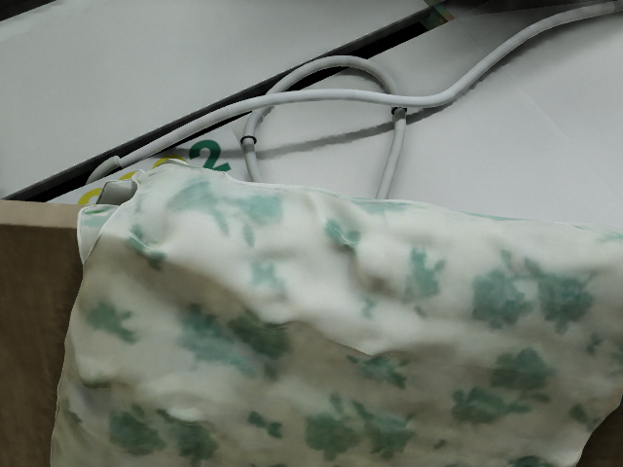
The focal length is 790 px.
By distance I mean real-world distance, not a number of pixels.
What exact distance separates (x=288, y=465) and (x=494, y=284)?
2.69 inches

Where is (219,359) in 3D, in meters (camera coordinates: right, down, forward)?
(-0.021, 0.029, 0.181)

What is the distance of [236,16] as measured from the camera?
57.8cm

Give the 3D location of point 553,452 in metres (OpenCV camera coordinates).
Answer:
(0.061, 0.055, 0.199)

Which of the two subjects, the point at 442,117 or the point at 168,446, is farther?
the point at 442,117

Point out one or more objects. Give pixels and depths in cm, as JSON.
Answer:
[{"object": "white cable", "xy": [282, 86], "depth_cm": 52.9}]

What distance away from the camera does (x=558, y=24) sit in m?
0.569

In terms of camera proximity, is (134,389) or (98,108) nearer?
(134,389)

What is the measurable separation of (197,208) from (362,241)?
0.038 m

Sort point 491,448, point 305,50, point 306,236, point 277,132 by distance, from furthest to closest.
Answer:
point 305,50, point 277,132, point 491,448, point 306,236

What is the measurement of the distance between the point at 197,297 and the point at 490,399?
0.074 m

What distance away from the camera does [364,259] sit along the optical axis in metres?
0.170

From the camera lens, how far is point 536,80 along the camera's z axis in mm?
551

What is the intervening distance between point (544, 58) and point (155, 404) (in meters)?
0.461

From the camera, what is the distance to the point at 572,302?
17.8 centimetres

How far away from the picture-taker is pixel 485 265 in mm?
176

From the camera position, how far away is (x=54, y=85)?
53.8 cm

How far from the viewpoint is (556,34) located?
57.5cm
